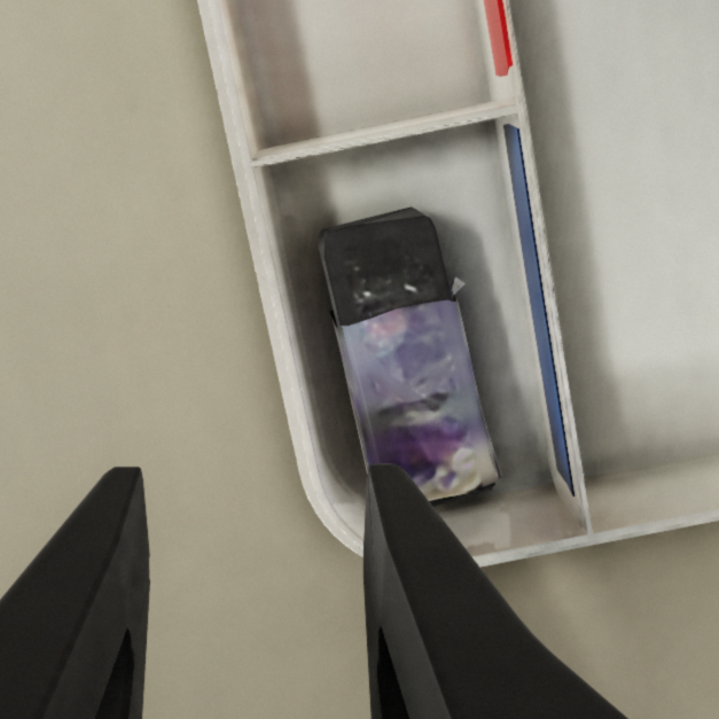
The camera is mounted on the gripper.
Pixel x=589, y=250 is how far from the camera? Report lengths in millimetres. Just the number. 173
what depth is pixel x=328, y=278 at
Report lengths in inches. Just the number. 6.2
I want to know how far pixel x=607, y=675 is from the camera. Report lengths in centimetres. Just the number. 19.1
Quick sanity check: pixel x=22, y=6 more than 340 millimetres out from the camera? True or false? false
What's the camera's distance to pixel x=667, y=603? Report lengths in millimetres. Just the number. 188
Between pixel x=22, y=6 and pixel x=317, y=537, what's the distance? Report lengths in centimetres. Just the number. 9.2
